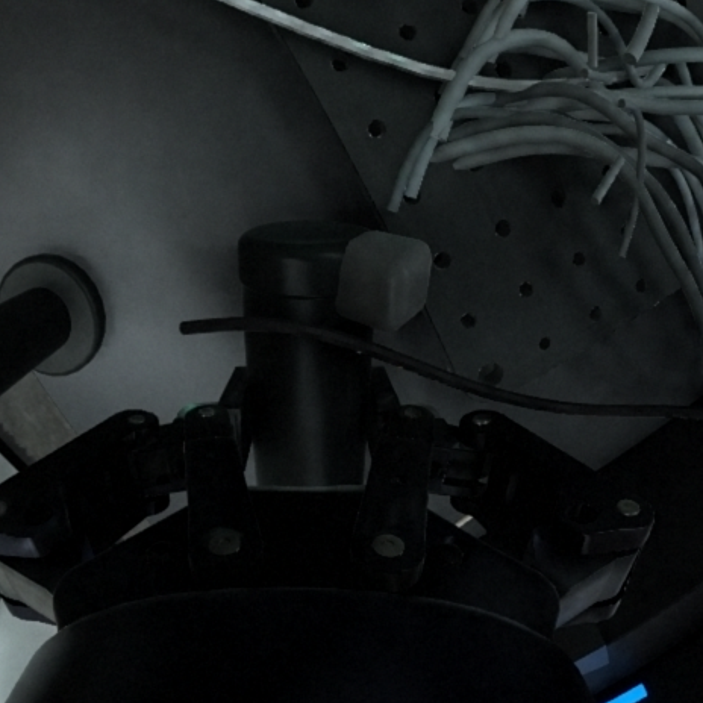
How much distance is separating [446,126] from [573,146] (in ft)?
0.142

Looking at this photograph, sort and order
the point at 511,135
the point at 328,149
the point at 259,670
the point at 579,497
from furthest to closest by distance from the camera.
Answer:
the point at 328,149, the point at 511,135, the point at 579,497, the point at 259,670

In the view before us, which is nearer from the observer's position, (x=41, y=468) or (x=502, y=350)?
(x=41, y=468)

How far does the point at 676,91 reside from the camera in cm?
12.9

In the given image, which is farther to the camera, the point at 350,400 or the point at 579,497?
the point at 350,400

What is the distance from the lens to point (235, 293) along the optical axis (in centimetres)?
17.8

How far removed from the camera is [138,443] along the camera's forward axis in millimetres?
111

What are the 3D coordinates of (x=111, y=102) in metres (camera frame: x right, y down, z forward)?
(-0.088, -0.091, 0.145)

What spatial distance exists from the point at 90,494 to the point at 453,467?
0.291 ft

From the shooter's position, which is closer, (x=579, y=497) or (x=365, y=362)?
(x=579, y=497)

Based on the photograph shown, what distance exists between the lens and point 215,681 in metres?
0.028

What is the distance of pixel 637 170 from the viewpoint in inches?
5.17

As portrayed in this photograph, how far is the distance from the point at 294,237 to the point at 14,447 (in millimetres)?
1428

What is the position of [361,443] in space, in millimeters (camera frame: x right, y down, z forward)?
(3, 29, 153)

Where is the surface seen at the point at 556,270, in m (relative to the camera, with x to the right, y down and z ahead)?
(0.078, -0.029, 0.171)

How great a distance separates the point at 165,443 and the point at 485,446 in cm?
8.1

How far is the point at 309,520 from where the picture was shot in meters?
0.087

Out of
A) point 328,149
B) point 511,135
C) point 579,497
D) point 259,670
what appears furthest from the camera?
point 328,149

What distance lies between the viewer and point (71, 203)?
15.8 centimetres

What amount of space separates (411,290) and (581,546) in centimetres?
6.8

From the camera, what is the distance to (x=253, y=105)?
0.501 feet

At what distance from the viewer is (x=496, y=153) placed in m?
0.148

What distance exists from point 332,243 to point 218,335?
0.083 m
